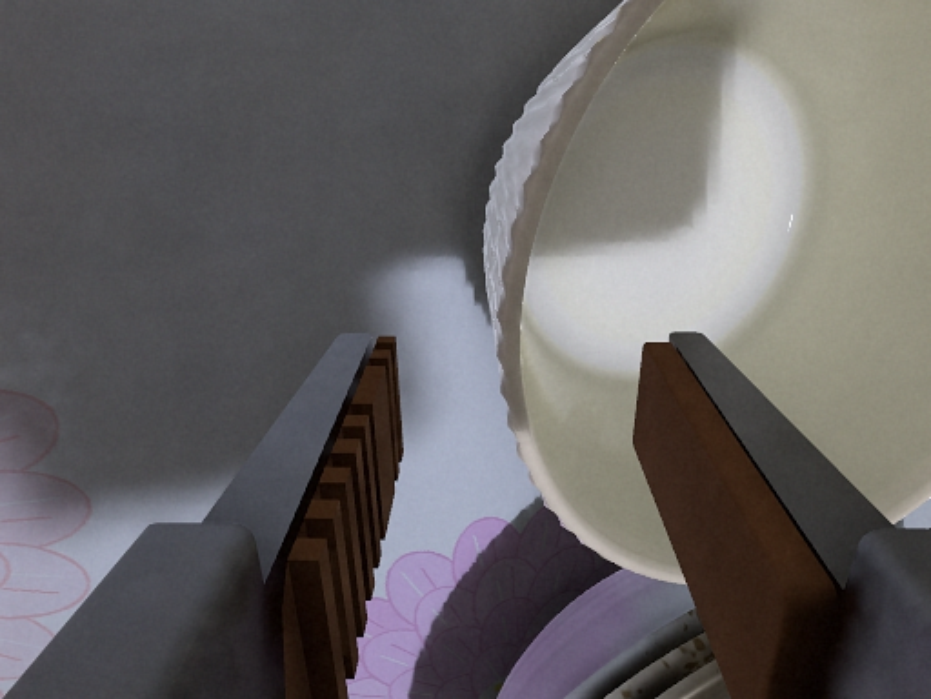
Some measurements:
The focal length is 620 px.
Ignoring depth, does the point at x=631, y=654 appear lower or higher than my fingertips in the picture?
lower
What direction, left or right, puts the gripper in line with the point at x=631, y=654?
right
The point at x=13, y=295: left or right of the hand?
left
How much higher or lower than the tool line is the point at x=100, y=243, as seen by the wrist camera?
0.6 centimeters up
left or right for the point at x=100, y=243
left
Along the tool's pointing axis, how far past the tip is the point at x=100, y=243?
4.6 centimeters
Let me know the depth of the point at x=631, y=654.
12.8 centimeters
